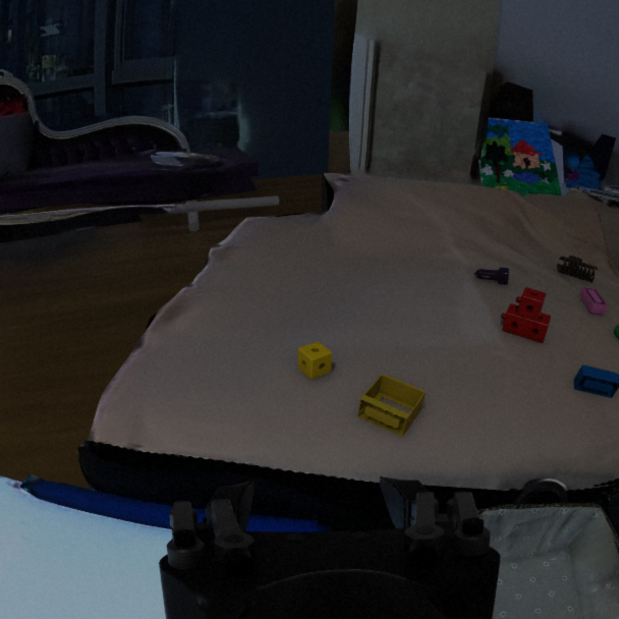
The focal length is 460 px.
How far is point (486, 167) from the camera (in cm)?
128.2
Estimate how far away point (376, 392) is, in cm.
59.5
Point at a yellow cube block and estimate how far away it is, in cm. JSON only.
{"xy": [313, 363], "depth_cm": 61.2}
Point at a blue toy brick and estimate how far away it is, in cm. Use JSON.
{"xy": [588, 376], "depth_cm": 56.0}
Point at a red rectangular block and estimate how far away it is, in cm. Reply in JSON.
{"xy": [515, 324], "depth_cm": 68.1}
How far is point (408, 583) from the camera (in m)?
0.083
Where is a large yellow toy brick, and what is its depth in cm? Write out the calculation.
Location: (387, 390)
Edges: (365, 392), (417, 415)
Size in the image = √((417 − 365)² + (415 − 392)²) = 57 px
Real size ≈ 7.1 cm
Depth = focal length × real size ÷ size in the image = 460 × 7.1 ÷ 57 = 57.3 cm
